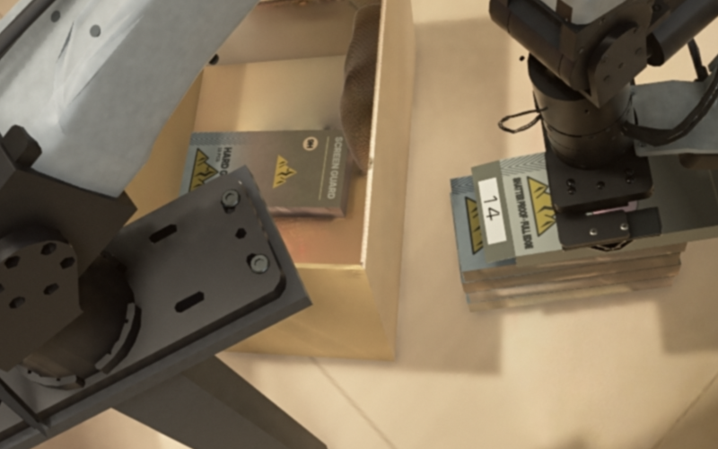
The nearer to the camera, of the protector box seen at (603, 280) and the point at (249, 154), is the protector box seen at (603, 280).
Between the point at (212, 358) and the point at (12, 163), the one that comes first in depth is the point at (12, 163).
The range from the camera to the point at (147, 16) is twelve inches.
The range from the camera to the point at (485, 278) is thirty-two inches.
